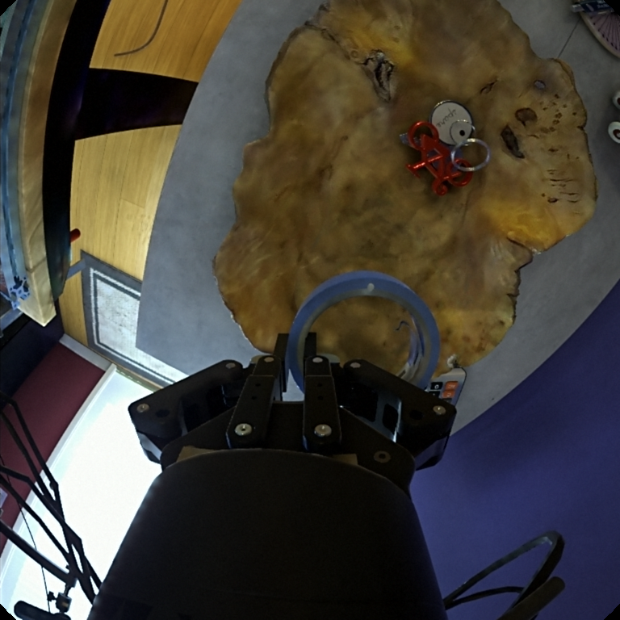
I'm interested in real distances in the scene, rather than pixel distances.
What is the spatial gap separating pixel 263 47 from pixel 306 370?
8.43 inches

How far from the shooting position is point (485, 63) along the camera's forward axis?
0.109 metres

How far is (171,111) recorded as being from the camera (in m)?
0.426

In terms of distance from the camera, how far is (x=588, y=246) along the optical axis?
0.189m

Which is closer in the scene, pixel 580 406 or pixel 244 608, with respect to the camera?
pixel 244 608

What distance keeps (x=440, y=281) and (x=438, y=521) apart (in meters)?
0.364

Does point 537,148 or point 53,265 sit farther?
point 53,265

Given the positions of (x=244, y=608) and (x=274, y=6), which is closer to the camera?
(x=244, y=608)

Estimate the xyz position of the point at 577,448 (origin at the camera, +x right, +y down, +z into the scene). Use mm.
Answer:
(290, 150, 199)

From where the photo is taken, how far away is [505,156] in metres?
0.148

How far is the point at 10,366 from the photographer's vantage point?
101.3 cm

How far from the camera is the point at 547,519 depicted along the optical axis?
0.606ft

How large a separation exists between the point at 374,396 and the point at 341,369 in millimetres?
21

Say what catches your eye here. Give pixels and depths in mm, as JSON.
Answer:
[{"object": "blue tape roll", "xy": [379, 286], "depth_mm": 161}]

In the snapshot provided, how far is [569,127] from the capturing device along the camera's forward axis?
0.106 metres

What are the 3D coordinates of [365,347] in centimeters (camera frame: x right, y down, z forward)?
(4.7, 3.2, 24.5)

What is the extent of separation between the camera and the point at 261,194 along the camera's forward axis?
0.582 feet

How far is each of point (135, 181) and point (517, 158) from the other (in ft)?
3.989
